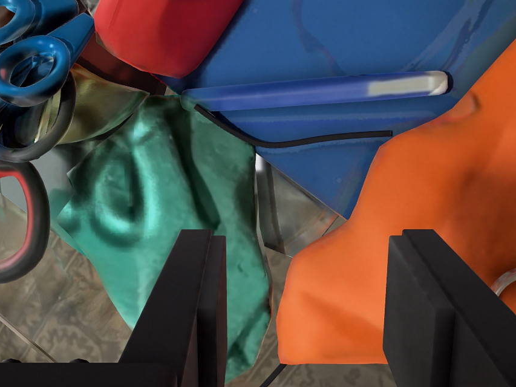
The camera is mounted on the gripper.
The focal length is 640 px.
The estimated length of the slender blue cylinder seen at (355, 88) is 13.3 centimetres.
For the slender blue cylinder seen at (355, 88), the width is 1.3 centimetres.
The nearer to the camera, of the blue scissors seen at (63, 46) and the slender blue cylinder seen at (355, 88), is the blue scissors.
